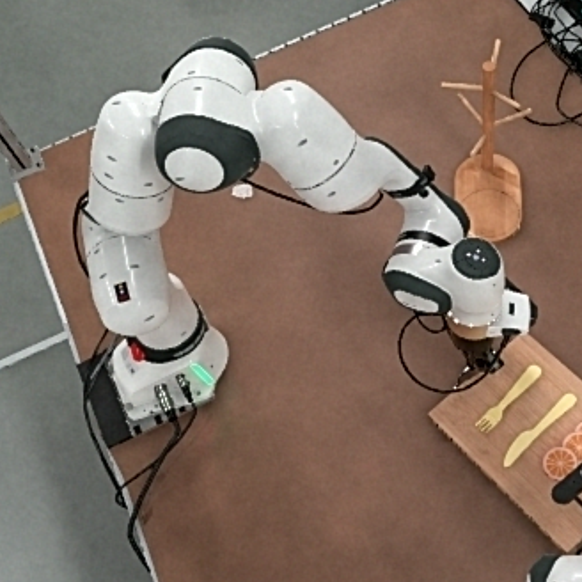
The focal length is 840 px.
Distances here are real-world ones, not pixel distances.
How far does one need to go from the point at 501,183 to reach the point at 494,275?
563 mm

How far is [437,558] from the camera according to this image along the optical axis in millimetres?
1332

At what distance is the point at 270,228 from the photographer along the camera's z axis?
173.5 cm

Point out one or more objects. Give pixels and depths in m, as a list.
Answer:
- wooden rack (474,183): 1.679 m
- wooden cutting board (527,478): 1.327 m

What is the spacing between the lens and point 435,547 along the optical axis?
1.341 m

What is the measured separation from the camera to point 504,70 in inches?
72.39

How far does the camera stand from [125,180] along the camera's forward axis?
1108 millimetres

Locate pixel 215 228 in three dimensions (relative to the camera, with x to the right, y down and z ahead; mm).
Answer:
(-151, -128, 1761)

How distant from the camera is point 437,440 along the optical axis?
4.703ft

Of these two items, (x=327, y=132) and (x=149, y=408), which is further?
(x=149, y=408)

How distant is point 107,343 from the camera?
166.7 centimetres

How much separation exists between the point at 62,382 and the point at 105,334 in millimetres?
964

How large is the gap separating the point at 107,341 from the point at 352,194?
2.476ft

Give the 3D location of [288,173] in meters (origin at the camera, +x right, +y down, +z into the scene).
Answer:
(-0.001, -0.148, 1.070)

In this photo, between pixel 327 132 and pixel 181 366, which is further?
pixel 181 366

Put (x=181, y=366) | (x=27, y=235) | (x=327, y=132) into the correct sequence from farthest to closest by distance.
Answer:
(x=27, y=235) > (x=181, y=366) > (x=327, y=132)

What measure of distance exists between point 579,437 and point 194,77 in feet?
2.706

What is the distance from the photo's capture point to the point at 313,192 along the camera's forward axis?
108.5 centimetres
